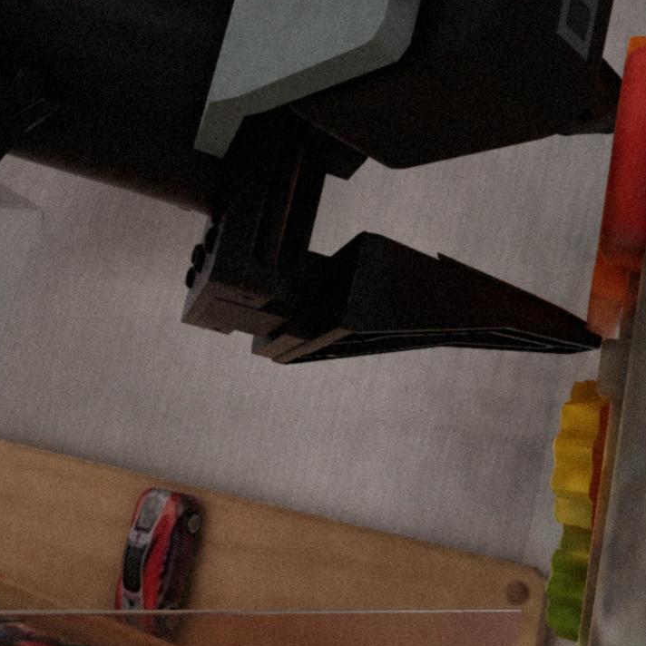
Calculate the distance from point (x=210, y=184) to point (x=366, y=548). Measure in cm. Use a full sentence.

The estimated distance from point (x=366, y=548) to point (x=210, y=184) is 17.6 centimeters.

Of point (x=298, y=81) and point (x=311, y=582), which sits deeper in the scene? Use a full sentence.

Of point (x=298, y=81) and point (x=311, y=582), the more remote from the camera is point (x=311, y=582).

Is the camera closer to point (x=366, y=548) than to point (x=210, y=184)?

no

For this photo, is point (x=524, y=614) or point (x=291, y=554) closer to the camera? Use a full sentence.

Out of point (x=524, y=614) and point (x=291, y=554), closest to the camera is point (x=524, y=614).

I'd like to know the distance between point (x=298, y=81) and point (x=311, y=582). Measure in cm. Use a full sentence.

Taking depth into account, point (x=298, y=81) and point (x=311, y=582) are 23.7 centimeters apart.

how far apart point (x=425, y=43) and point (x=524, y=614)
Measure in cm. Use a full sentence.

The Euclidean distance from point (x=425, y=43) to point (x=524, y=614) measures 21.5 centimeters.

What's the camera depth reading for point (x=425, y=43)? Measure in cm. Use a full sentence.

The estimated depth of point (x=425, y=43) from the camera is 10.3 centimeters.

